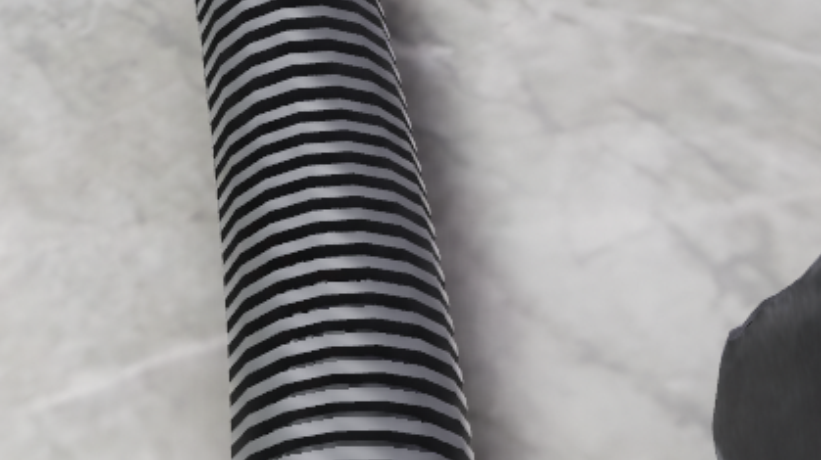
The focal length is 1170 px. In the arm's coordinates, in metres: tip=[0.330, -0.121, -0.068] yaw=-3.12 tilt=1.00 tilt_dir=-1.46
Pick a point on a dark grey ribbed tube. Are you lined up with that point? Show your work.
Dark grey ribbed tube: at (287, 46)
Spot straight below the gripper: (331, 419)
Offset right in the picture ≈ -0.005 m
Offset up in the picture ≈ 0.049 m
Picture right, in the arm's axes = (cos(yaw), sin(yaw)) = (cos(-3.12), sin(-3.12)) = (-1.000, -0.022)
Picture up, in the arm's axes = (-sin(yaw), cos(yaw)) = (0.022, -1.000)
Move = offset right × picture right + offset up × picture up = -0.005 × (-1.000, -0.022) + 0.049 × (0.022, -1.000) = (0.006, -0.049) m
Goal = tip + move = (0.330, -0.121) + (0.006, -0.049) = (0.336, -0.170) m
Distance to move = √(0.006² + (-0.049)²) = 0.049 m
Lined up (within 0.02 m)? 0.049 ≥ 0.02, so no
